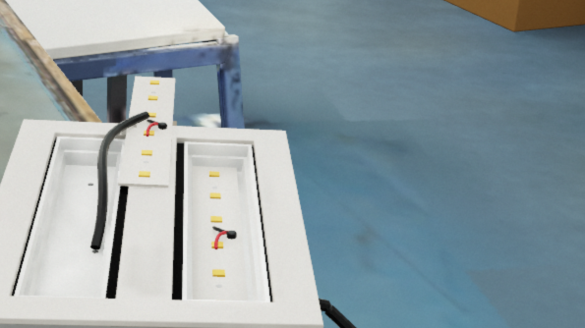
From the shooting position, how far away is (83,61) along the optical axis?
149.0 cm

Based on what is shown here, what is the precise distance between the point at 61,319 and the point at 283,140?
158 mm

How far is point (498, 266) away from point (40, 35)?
1.060 meters

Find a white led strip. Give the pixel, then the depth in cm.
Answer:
(150, 170), 43.1 cm

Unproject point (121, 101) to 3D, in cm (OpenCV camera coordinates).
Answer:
(-31.2, -11.4, 218.3)

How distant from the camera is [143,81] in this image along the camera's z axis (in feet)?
1.705

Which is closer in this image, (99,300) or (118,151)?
(99,300)

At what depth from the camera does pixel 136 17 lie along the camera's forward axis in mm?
1618

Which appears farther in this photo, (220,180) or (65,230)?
(220,180)

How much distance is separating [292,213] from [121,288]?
78mm

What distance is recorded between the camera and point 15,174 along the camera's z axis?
42.2 centimetres

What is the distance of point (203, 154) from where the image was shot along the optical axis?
1.529 feet

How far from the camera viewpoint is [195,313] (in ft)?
1.122

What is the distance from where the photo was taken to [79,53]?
1.494m

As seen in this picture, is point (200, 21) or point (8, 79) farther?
point (200, 21)

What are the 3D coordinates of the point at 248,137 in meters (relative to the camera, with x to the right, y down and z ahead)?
(-0.017, -0.010, 0.470)

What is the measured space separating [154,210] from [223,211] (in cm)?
3.4

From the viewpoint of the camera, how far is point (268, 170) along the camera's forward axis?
1.451 feet

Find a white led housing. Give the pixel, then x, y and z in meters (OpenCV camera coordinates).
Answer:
(73, 321), at (-0.062, 0.044, 0.335)
